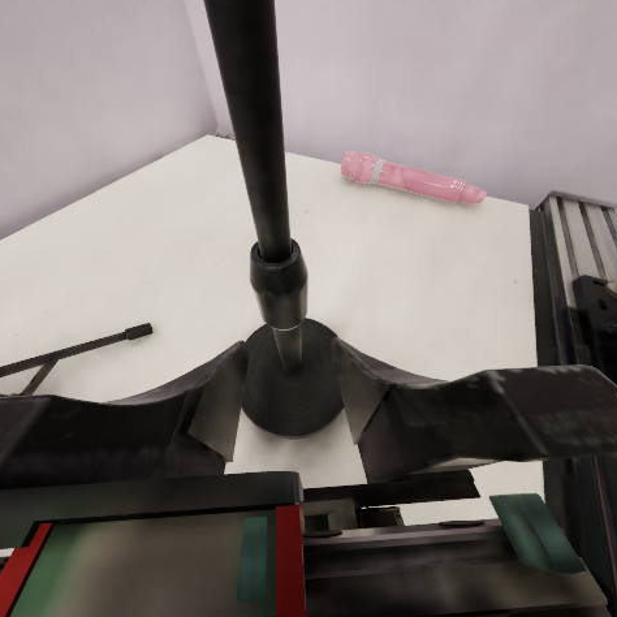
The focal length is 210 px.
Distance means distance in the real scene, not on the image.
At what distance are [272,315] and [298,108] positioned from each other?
0.560 meters

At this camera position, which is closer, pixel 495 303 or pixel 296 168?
pixel 495 303

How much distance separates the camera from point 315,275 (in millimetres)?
272

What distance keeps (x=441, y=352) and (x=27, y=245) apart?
1.896 ft

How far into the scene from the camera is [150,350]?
0.695 feet

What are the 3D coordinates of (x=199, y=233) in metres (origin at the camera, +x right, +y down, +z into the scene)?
(-0.169, -0.115, 0.314)

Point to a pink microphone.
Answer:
[414, 177]

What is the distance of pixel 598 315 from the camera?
23.7 centimetres

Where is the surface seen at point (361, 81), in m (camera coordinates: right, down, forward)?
(0.092, -0.406, 0.377)

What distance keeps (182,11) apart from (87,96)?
0.878ft

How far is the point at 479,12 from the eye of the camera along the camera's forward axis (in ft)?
0.931

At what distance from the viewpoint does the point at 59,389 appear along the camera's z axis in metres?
0.189

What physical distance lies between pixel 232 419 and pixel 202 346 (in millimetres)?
132

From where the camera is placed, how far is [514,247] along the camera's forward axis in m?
0.306

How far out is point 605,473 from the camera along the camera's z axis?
16.8cm

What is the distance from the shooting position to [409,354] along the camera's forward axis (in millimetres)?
217

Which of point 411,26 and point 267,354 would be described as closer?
point 267,354

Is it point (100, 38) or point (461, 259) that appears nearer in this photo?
point (461, 259)
